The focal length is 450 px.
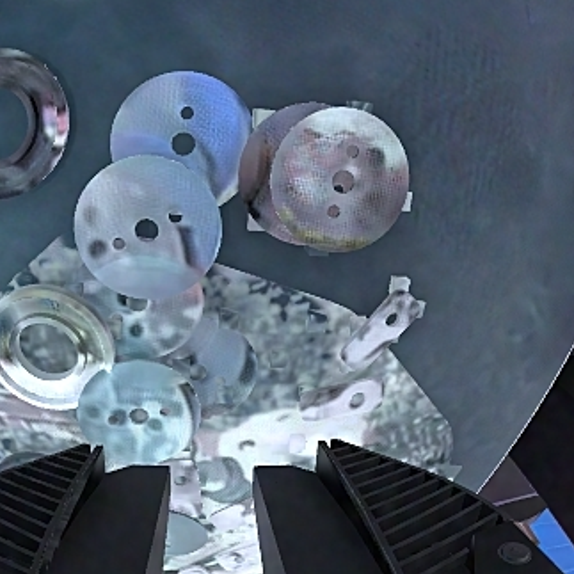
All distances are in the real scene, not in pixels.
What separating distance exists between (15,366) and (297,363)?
10.2 centimetres

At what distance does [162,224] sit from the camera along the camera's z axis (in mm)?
125

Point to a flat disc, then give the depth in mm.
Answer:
[297, 187], 129 mm

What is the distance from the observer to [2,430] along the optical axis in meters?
0.15

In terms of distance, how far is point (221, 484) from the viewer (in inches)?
7.01

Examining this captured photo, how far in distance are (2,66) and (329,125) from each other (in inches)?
3.94

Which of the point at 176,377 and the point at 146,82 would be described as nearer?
the point at 146,82

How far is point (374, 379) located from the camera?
167 millimetres

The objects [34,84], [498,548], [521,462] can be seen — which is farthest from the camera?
[521,462]

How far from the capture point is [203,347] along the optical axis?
153 millimetres

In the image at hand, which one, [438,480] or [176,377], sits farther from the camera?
[176,377]

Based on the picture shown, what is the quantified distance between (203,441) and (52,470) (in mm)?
100

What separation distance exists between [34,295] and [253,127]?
86 millimetres

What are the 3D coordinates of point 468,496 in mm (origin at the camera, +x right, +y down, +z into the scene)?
(34, 37, 70)

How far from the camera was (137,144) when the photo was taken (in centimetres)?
12.3

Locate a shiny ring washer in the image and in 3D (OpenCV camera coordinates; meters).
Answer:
(61,306), at (-0.072, 0.007, 0.130)

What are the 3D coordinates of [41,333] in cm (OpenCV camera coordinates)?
(-8.5, 1.7, 13.9)

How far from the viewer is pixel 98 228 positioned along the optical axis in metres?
0.12

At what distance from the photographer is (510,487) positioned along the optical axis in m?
0.74

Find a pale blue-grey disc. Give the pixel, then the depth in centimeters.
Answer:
(171, 386), 14.7 centimeters
